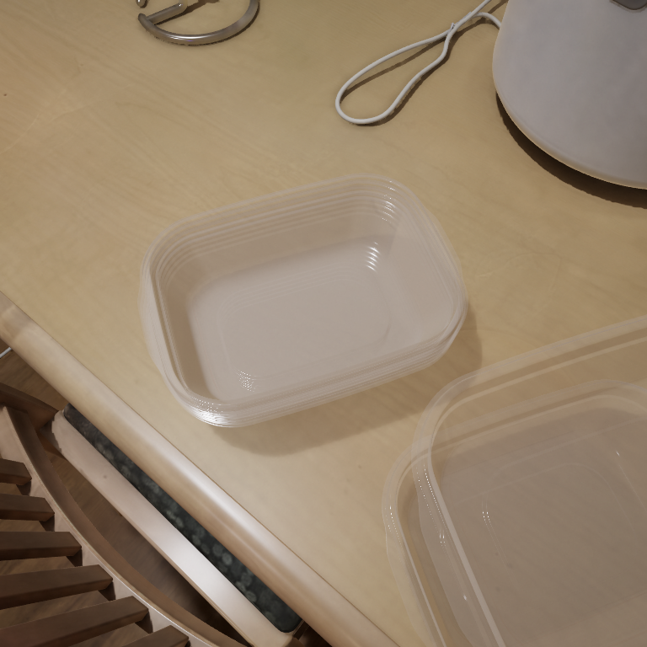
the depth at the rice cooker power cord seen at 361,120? approx. 53.7 centimetres
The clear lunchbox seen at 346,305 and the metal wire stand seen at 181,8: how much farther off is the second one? approx. 19.2 centimetres
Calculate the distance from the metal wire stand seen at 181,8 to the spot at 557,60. approx. 40.7 centimetres
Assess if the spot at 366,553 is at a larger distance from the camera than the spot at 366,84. no
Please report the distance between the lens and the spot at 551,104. approx. 45.7 centimetres
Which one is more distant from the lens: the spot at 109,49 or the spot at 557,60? the spot at 109,49
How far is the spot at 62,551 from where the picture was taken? approx. 53.2 centimetres
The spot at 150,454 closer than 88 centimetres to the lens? yes
